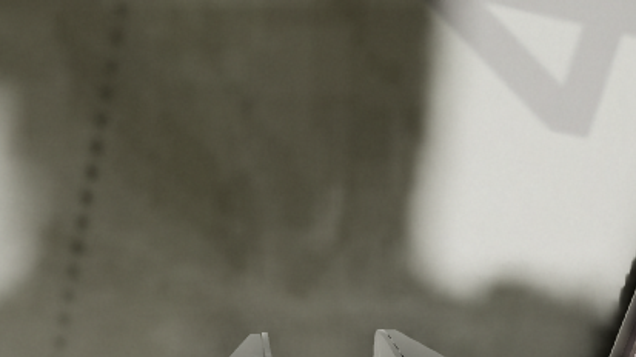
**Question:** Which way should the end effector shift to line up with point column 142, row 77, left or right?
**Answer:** left

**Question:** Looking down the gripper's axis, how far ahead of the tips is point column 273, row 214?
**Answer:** 1.5 cm

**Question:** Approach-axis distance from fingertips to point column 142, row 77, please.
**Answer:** 1.6 cm

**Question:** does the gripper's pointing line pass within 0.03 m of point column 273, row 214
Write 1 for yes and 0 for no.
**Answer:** 1

